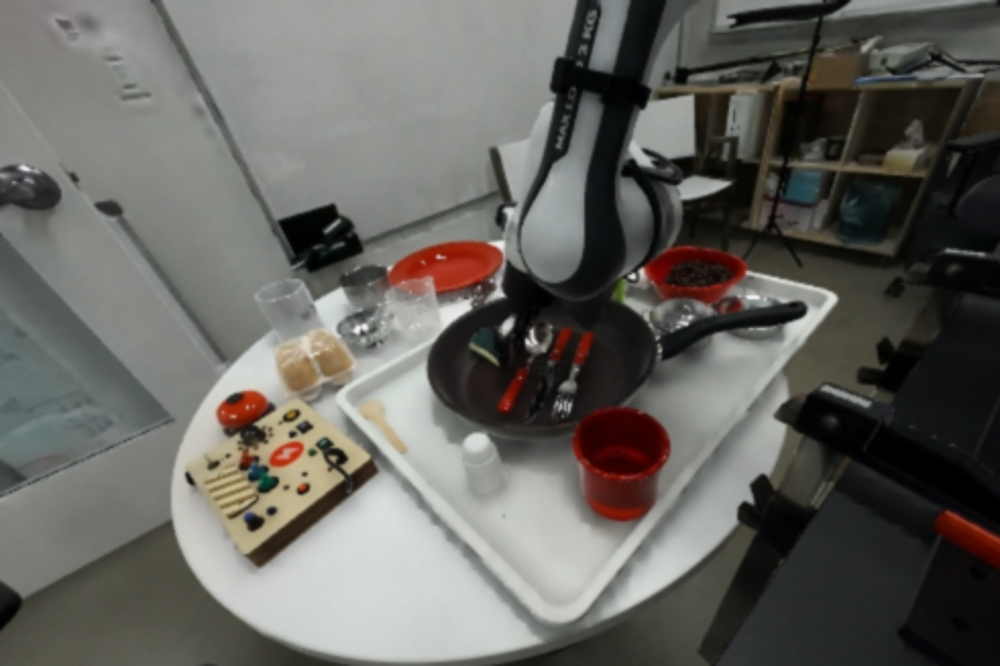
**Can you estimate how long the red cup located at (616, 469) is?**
approx. 11.2 centimeters

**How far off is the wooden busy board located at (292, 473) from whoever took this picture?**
approx. 48.4 centimeters

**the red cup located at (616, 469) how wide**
approx. 7.4 centimeters

